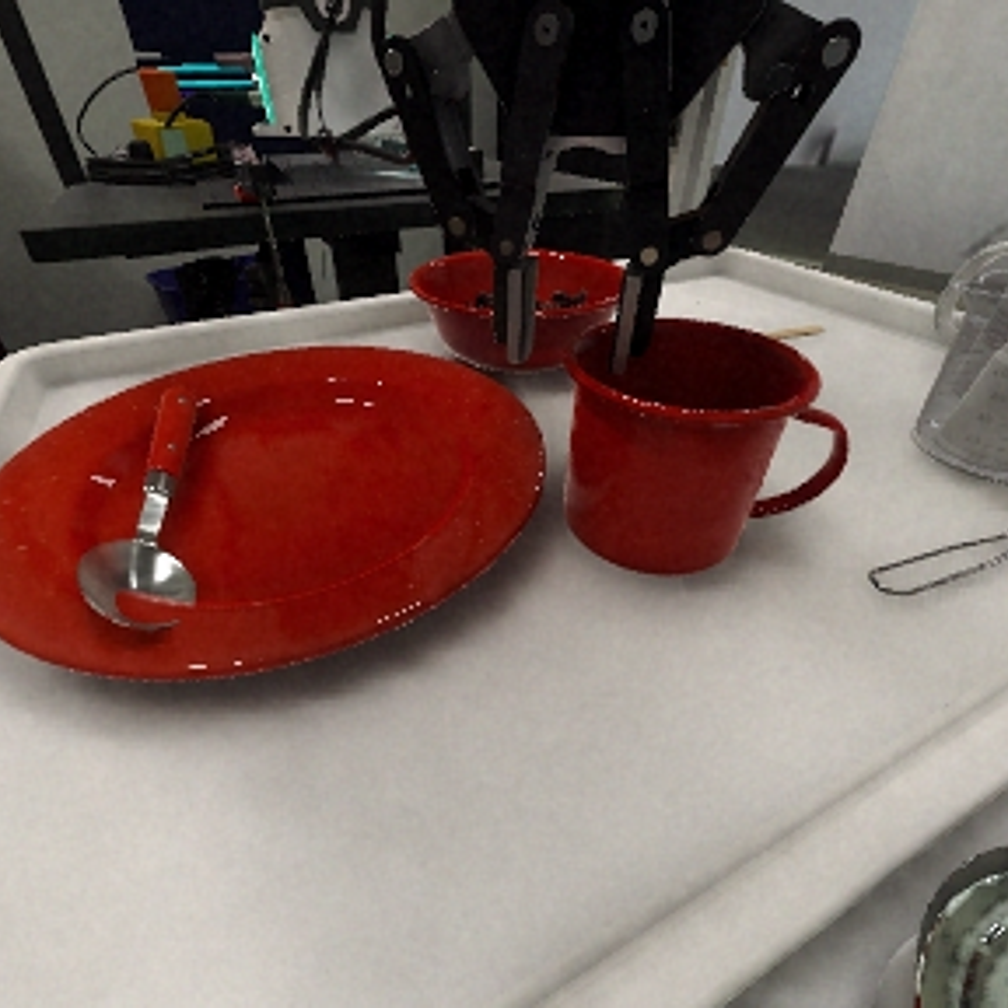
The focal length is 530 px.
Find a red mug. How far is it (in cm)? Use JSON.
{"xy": [659, 453], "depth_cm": 18.3}
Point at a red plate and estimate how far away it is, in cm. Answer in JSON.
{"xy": [295, 491], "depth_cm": 26.4}
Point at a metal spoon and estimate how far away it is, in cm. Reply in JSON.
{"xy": [103, 568], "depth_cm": 19.8}
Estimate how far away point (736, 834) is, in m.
0.145
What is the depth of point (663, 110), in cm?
14.8
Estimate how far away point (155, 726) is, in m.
0.171
